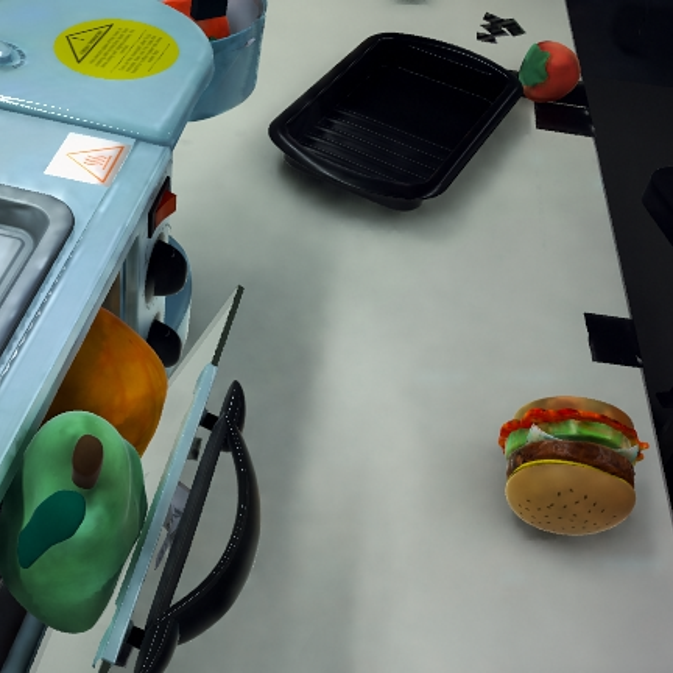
### Would the toy hamburger at [581, 458] go between two walls 3.4 centimetres apart?
nope

### In the actual world, the toy hamburger at [581, 458] is how far from the green toy pear at [69, 497]? Answer in cm. No need to be exact.
33 centimetres

### Could you estimate how far the toy fruit at [539, 77] is from the camera? Answer in cm. No need to be exact.
89 centimetres

